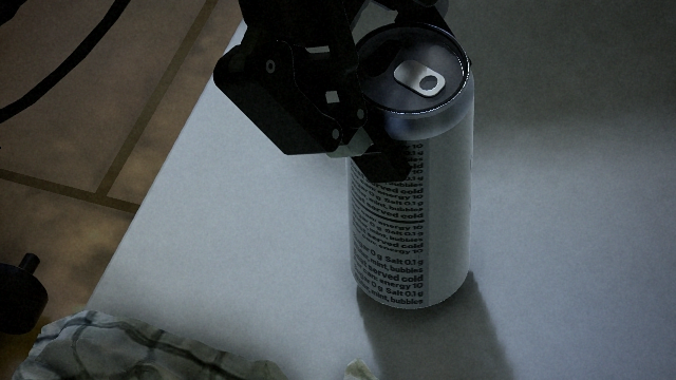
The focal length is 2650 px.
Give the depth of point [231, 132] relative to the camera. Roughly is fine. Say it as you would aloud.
one hundred thirty-four centimetres
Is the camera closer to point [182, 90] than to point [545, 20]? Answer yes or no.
no
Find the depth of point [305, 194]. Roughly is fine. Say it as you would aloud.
one hundred thirty-two centimetres
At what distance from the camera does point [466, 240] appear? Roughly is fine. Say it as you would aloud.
one hundred twenty-four centimetres
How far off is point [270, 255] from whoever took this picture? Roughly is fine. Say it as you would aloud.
one hundred thirty centimetres
